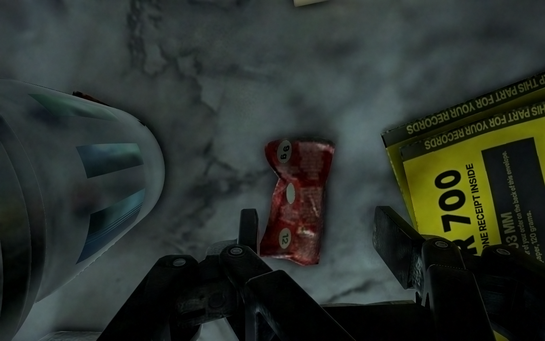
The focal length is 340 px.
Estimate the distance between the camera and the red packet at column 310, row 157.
0.170m

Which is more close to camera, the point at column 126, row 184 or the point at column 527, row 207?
the point at column 126, row 184

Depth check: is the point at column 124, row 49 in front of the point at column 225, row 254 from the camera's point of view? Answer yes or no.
no

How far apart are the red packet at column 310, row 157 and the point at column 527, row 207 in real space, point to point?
0.113m

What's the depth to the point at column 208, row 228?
0.184m

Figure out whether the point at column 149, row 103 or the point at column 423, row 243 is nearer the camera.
the point at column 423, row 243

